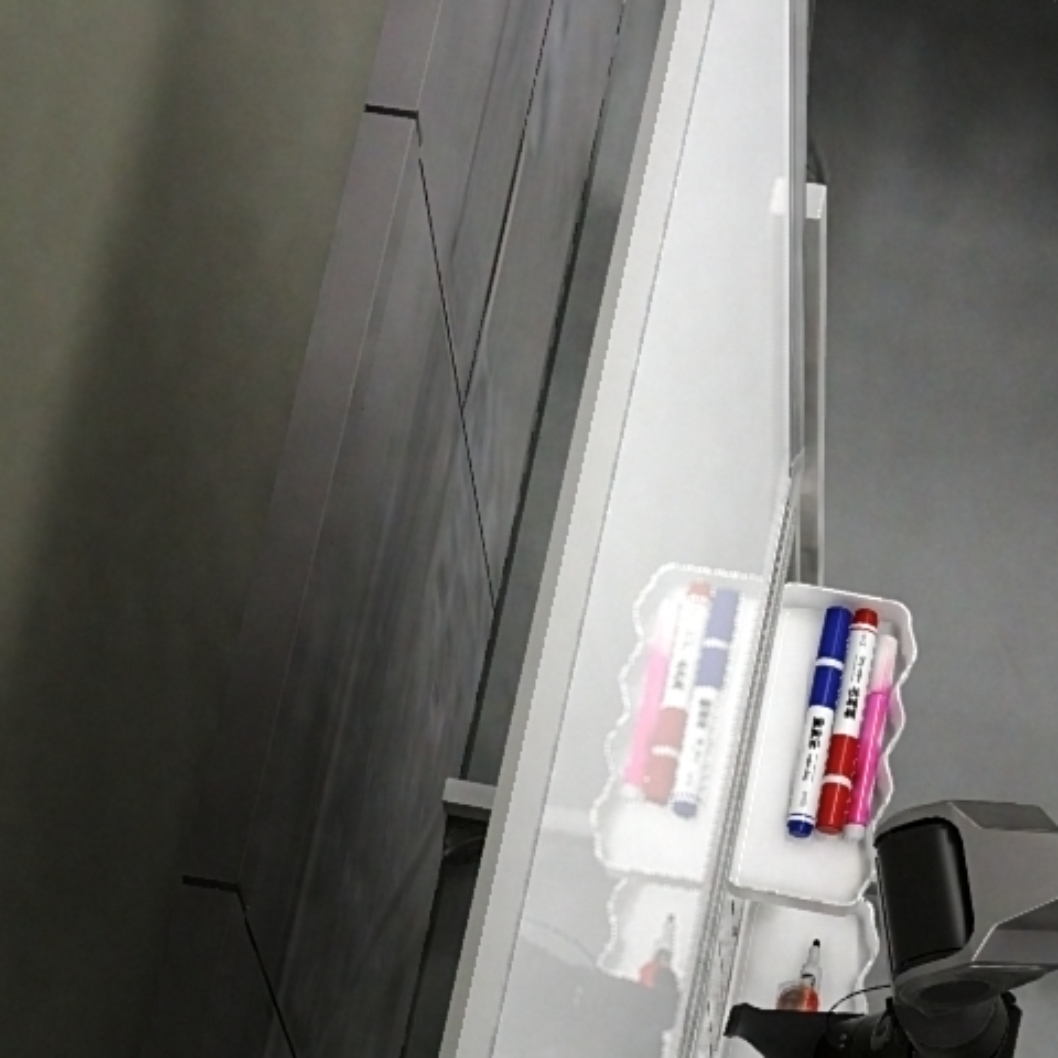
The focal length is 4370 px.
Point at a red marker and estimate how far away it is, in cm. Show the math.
Location: (834, 799)
Edges: (826, 835), (869, 608)
Size in pixels = √((869 - 826)² + (835 - 608)²) = 231 px
Actual size ≈ 14.5 cm
Depth = focal length · actual size / size in pixels = 4370 · 14.5 / 231 = 274.3 cm
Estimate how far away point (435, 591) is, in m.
3.018
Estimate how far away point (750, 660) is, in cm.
245.7
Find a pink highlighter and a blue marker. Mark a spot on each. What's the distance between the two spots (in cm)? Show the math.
Pink highlighter: pixel (869, 719), depth ≈ 262.2 cm
Blue marker: pixel (810, 790), depth ≈ 260.0 cm
Offset in the image plane ≈ 5.5 cm
Depth offset = 262.2 - 260.0 = 2.2 cm
Total distance = √(offset in the image plane² + depth offset²) = √(5.5² + 2.2²) = 5.9 cm
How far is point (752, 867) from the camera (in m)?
2.597
